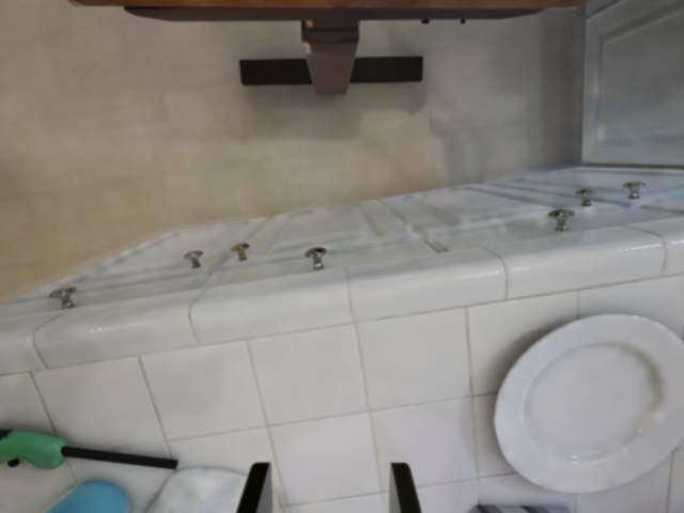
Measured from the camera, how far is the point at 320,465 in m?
0.41

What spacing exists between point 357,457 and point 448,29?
1.22 m

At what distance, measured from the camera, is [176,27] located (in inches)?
43.93

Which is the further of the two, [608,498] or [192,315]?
[608,498]

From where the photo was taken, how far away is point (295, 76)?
1121 mm

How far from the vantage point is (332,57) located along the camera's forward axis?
69.7 cm

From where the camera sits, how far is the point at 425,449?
16.14 inches

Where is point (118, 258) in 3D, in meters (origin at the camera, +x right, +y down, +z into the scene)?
(-0.508, 0.004, 0.831)

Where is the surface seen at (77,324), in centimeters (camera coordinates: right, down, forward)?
(-26.5, 6.8, 36.6)

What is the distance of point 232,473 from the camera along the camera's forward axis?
404 millimetres

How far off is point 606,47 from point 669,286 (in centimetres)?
94.1

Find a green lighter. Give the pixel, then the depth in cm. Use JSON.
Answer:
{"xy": [36, 448], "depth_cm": 37.3}

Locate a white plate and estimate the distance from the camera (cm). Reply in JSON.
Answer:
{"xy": [580, 406], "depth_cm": 39.4}

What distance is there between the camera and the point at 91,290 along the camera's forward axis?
0.59m

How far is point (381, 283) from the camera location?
0.36 m

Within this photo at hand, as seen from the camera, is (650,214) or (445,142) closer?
(650,214)

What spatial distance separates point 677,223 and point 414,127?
91.8 centimetres
